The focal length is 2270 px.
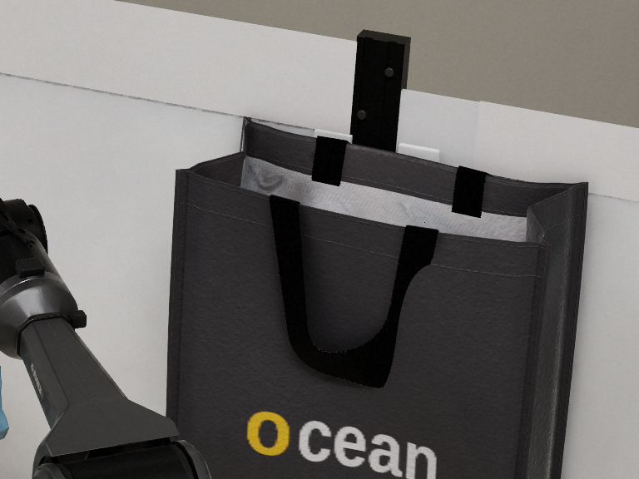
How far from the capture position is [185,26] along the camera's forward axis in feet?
6.077

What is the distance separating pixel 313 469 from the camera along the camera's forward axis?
181.8 cm

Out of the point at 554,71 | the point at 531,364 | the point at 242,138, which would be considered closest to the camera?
the point at 531,364

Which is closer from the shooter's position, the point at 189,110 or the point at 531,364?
the point at 531,364

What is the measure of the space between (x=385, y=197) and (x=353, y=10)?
36.82 inches

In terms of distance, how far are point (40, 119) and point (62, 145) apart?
0.029m

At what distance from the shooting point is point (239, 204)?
173.7 centimetres

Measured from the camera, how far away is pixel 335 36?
2751mm

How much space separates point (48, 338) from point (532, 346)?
460 millimetres

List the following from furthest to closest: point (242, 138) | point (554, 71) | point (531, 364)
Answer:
point (554, 71)
point (242, 138)
point (531, 364)

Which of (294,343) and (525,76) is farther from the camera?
(525,76)

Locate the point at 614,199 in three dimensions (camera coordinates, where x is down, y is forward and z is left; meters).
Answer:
(-0.031, 1.798, -0.234)

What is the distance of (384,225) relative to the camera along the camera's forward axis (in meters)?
1.689

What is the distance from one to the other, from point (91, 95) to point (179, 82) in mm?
84

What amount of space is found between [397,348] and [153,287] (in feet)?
0.997

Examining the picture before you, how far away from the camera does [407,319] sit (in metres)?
1.719

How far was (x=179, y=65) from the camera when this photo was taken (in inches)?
73.51

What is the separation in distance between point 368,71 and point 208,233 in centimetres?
19.1

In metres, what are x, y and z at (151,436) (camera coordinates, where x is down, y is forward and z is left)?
(0.115, 1.323, 0.098)

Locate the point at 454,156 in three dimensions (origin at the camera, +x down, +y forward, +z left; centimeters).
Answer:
(-6.7, 182.6, -10.9)

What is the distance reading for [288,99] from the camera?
1.849 meters

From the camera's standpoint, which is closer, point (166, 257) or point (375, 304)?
point (375, 304)

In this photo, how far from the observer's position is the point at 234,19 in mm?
2784
